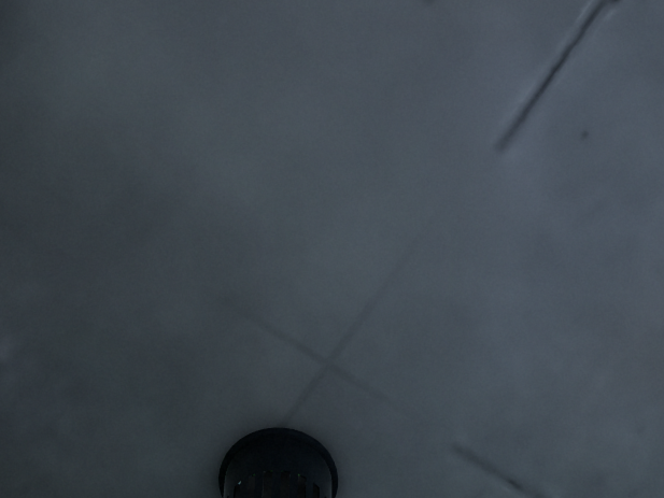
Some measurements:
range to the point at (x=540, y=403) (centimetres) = 50.5
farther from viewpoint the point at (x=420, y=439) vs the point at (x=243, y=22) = point at (x=420, y=439)
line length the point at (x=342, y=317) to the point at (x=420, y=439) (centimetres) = 10.0
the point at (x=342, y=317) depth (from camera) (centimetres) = 48.4
